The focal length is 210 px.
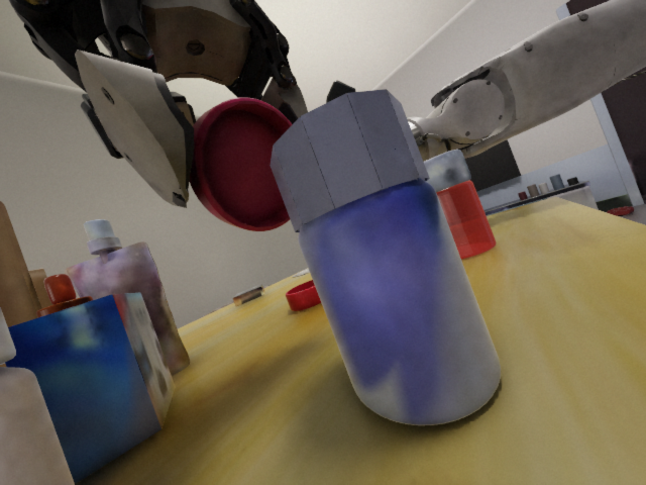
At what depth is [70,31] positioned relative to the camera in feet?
0.240

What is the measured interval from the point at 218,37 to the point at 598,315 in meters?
0.197

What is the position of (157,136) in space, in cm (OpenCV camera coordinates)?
(-5.1, -3.2, 6.3)

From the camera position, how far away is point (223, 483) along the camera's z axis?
63 millimetres

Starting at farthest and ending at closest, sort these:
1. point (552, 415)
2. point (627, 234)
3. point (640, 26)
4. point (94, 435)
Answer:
point (640, 26), point (627, 234), point (94, 435), point (552, 415)

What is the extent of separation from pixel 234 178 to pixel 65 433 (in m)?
0.133

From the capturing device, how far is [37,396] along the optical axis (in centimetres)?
6.0

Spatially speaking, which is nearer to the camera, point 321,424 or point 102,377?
point 321,424

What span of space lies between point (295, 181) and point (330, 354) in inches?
3.71

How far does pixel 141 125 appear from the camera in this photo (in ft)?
0.206

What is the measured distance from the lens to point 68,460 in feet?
0.281

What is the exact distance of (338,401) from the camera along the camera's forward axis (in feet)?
0.254

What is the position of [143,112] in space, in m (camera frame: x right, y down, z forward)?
(-0.053, -0.038, 0.061)

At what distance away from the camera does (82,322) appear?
0.095 meters

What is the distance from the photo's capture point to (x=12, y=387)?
5.5cm

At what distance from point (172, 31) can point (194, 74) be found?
0.028 meters

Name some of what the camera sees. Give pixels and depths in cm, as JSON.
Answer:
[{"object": "cylindrical container", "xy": [420, 321], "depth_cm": 5.4}, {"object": "small dark box", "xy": [239, 296], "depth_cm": 42.6}]

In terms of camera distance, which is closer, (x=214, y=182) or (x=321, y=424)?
(x=321, y=424)
